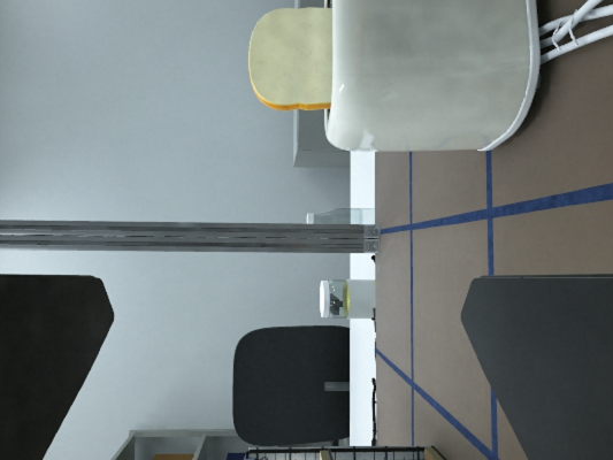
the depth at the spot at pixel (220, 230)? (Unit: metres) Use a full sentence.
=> Seen from the camera, the spot at pixel (220, 230) lies at a depth of 0.856 metres.
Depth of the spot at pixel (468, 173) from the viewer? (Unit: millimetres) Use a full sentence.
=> The range from the camera to the spot at pixel (468, 173) is 465 millimetres.
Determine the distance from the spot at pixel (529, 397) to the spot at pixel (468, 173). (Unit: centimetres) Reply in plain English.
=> Straight-line distance, the spot at pixel (529, 397) to the spot at pixel (468, 173): 43.6 centimetres.
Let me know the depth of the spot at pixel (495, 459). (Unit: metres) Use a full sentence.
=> The spot at pixel (495, 459) has a depth from the camera of 0.403 metres.
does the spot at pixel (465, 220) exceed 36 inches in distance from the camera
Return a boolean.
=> false
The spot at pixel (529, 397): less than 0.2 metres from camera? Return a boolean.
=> true
